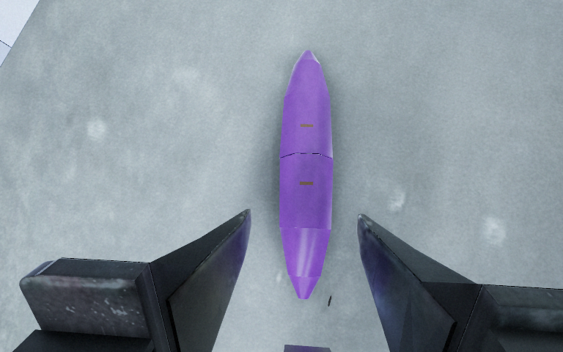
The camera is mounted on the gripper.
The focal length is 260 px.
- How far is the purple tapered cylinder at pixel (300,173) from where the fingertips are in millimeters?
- Estimated at 32 mm.
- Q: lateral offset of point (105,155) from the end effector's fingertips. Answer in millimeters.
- 153 mm left, more or less.
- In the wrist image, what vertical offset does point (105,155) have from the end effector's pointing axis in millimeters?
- You need 9 mm up.
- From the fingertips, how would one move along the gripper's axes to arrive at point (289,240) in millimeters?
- Roughly 7 mm left, 20 mm down and 10 mm forward.
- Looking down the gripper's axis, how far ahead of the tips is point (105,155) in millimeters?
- Something like 65 mm.
